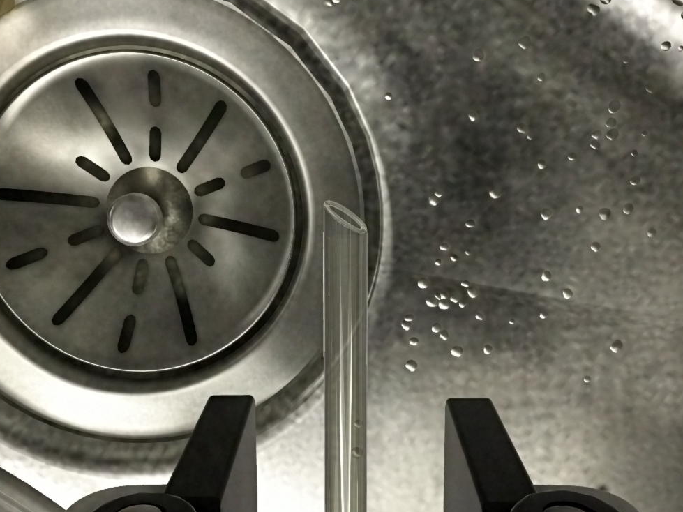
What's the depth to the sink drain strainer @ (131,227)? Give it in centimeters.
Answer:
19.1 centimeters or so.
What's the camera depth reading for the clear straw @ (337,342)? Give it in centimeters.
Answer:
The clear straw @ (337,342) sits about 17.7 centimeters away.
How far into the scene is pixel (583,190), counting from the camera? Give it in centimeters.
Answer:
17.9 centimeters.
Q: distance between pixel (224,5) and the clear straw @ (337,342)? Give it in centimeters.
Answer:
I get 8.3 centimeters.
Pixel (662,125) closer than 39 centimeters to the lens? (Y/N)
Answer:
Y
distance pixel (310,370) and the sink drain strainer @ (131,227)
Give it in centimeters.
Answer:
Around 5.7 centimeters.
